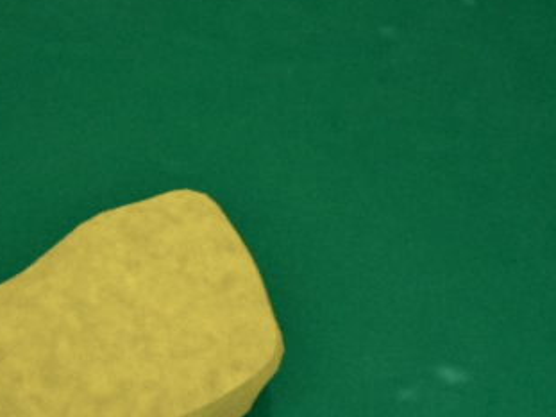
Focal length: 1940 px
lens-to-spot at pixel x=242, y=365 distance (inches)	12
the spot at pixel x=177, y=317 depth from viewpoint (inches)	12
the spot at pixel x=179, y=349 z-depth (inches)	12
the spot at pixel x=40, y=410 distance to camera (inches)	12
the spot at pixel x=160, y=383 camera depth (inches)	12
